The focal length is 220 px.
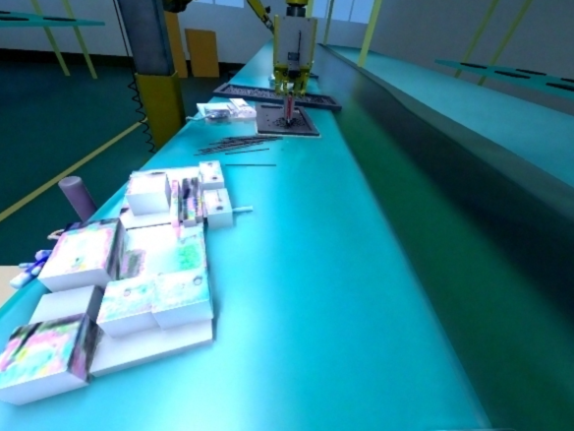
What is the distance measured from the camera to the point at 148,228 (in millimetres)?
294

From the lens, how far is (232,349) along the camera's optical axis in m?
0.211

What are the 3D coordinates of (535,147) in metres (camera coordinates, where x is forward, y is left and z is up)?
(0.764, -0.818, 0.228)

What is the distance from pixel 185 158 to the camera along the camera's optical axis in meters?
0.467

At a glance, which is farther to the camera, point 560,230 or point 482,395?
point 560,230

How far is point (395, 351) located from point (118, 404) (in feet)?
0.811

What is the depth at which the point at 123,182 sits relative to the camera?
1.634m

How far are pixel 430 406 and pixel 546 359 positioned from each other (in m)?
0.156

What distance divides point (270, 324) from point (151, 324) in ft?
0.366

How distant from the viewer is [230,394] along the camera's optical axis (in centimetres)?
18.7

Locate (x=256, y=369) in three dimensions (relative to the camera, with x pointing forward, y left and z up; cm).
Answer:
(20.2, 2.9, -13.8)

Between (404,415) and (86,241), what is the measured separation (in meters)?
0.340

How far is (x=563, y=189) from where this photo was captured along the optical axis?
546mm

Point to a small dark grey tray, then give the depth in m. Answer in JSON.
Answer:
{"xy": [268, 110], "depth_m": 0.760}

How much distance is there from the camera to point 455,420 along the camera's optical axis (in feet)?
0.635

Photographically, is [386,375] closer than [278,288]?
Yes

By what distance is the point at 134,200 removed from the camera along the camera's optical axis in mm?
293

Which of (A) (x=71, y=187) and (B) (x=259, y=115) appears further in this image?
(B) (x=259, y=115)

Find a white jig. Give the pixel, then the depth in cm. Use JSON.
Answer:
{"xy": [99, 319], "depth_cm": 17.6}
